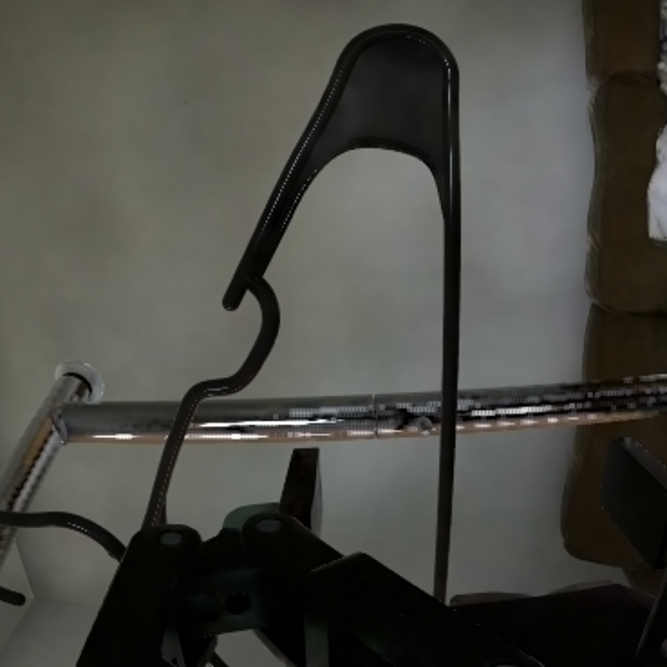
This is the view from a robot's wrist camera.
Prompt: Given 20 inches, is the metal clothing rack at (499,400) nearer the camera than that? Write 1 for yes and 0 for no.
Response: 1

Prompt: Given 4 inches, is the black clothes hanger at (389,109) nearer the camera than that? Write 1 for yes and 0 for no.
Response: 0

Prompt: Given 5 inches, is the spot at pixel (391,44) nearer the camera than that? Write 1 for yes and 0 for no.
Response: 0

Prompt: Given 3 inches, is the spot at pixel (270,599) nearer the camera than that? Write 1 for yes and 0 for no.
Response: 0

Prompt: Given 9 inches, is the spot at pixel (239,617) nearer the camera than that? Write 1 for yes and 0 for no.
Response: 1

